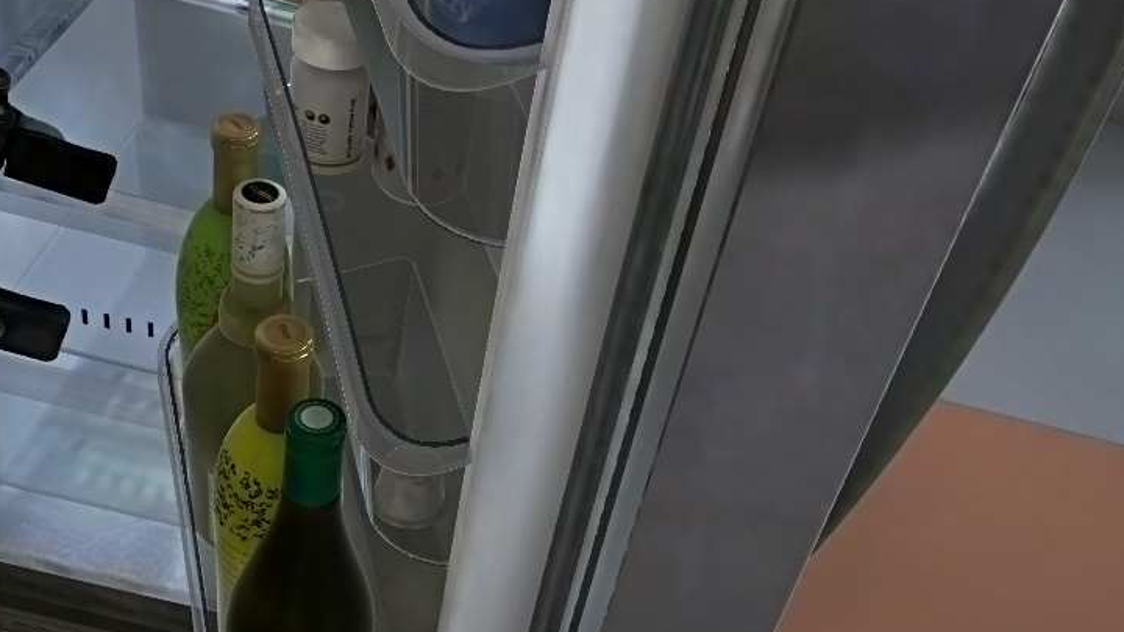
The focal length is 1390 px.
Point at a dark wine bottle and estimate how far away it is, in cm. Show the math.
Position in the image: (288, 598)
Endpoints: (242, 570), (371, 592)
Size in pixels = √((371 − 242)² + (592 − 570)²) = 131 px
Real size ≈ 6.7 cm
Depth = focal length × real size / size in pixels = 1390 × 6.7 / 131 = 71.1 cm
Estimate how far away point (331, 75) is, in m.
0.765
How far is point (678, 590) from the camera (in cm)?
61.1
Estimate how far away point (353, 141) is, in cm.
80.0
